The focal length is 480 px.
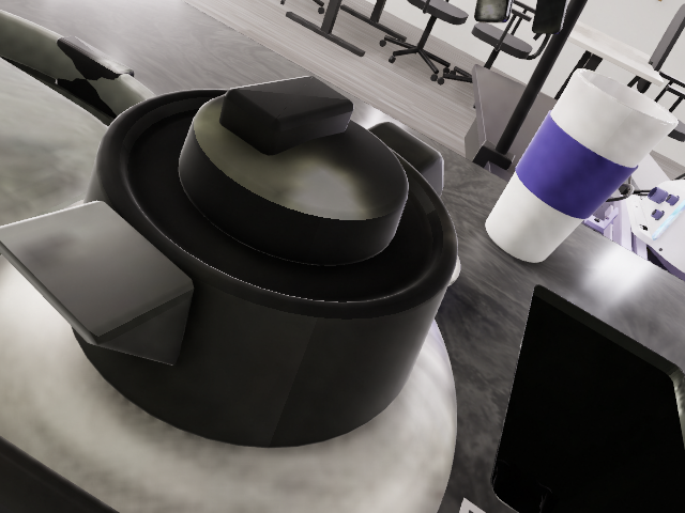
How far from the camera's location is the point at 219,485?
0.328 feet

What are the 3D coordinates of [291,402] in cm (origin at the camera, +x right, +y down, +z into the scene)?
(-1.0, 3.0, 9.8)

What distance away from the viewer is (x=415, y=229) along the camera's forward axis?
127mm

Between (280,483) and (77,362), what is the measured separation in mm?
52

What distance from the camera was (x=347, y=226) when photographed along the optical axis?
9.7cm

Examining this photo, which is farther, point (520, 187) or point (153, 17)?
point (153, 17)

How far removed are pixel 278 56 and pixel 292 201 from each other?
23.76 inches

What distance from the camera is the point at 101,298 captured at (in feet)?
0.235

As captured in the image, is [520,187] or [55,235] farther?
[520,187]

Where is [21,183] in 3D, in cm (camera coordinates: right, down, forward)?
(-11.9, -2.7, 17.5)

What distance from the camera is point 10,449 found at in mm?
65

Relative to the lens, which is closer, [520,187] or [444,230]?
[444,230]

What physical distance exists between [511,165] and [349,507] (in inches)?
39.09

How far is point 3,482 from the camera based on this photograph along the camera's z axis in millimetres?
61

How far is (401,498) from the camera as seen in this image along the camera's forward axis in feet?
0.396

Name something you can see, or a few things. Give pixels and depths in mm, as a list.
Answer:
- white cup (589, 159): 384 mm

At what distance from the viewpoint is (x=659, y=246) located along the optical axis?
2.419 feet

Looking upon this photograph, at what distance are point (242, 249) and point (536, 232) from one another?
393 mm
